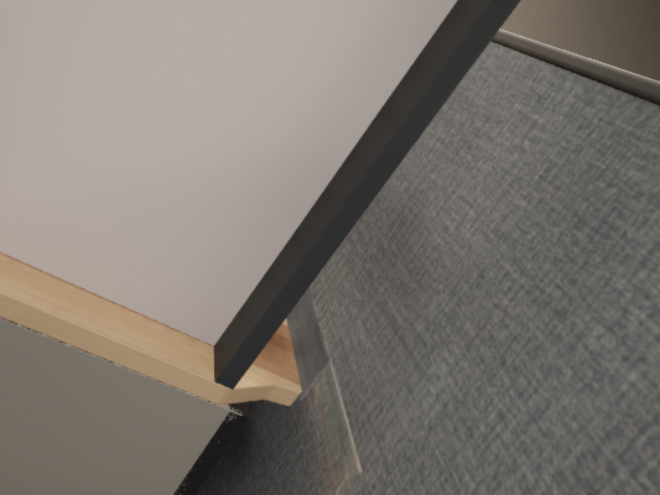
- the surface at [133, 248] depth (from camera): 295 millimeters
- closest to lens, the surface at [155, 479] or the surface at [32, 225]: The surface at [32, 225]
- camera range to the surface at [61, 8]: 243 millimeters
- line length the surface at [155, 479] to the surface at [133, 248]: 129 millimeters
- distance the surface at [108, 109] to the surface at [55, 177]: 41 millimeters
- the surface at [55, 177] depth estimate: 273 millimeters
- the surface at [279, 129] z distance from camera: 282 millimeters
